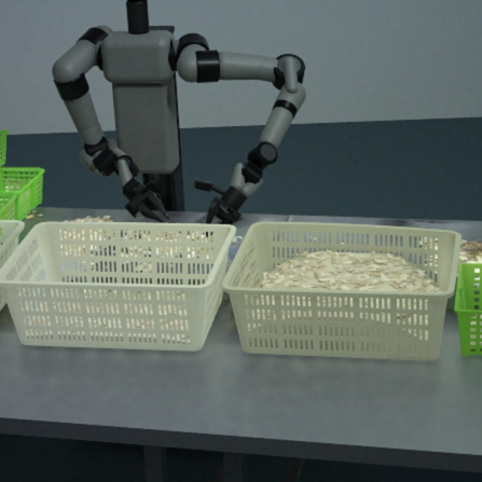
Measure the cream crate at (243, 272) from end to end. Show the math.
Real size ≈ 50.8 cm
Opposite edges: (221, 285), (452, 295)
Size in pixels = sqrt((452 - 221)^2 + (295 - 285)^2) = 231 px
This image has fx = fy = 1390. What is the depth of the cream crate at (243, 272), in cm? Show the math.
Distance from the camera = focal length * real size / size in pixels = 1390 * 50.8 / 231 = 305.7 cm
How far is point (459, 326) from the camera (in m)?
3.076
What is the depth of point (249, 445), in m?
2.866
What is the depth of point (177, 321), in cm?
329.1
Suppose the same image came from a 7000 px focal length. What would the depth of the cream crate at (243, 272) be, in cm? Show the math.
Distance from the camera = focal length * real size / size in pixels = 7000 * 50.8 / 231 = 1539.4 cm
